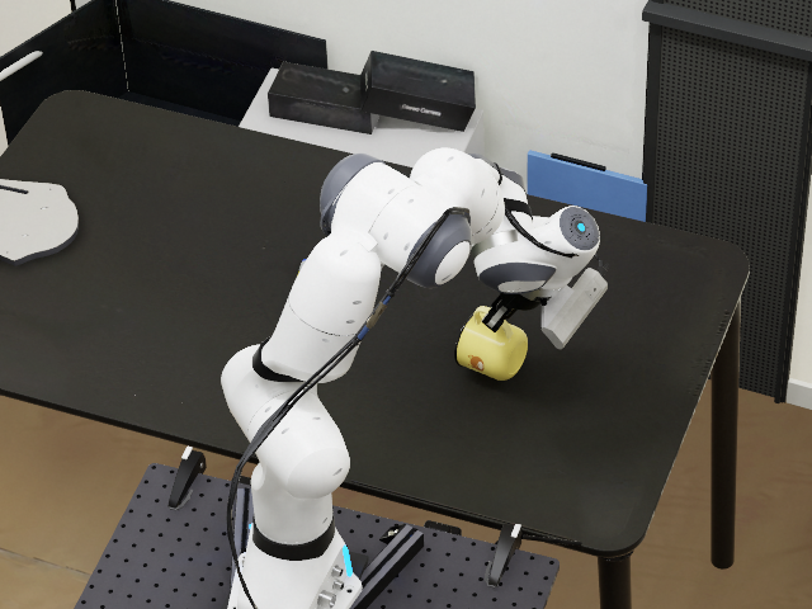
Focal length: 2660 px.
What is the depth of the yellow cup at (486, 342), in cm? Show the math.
Real span: about 11.5 cm
Endpoints: (460, 329), (523, 361)
Span in the image = sqrt((523 - 460)^2 + (361 - 329)^2) = 71 px
Distance from the camera = focal length * real span / span in the image = 2660 * 11.5 / 71 = 430.8 cm
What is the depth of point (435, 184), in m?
3.507
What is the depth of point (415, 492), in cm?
404.1
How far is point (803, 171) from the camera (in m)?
4.736
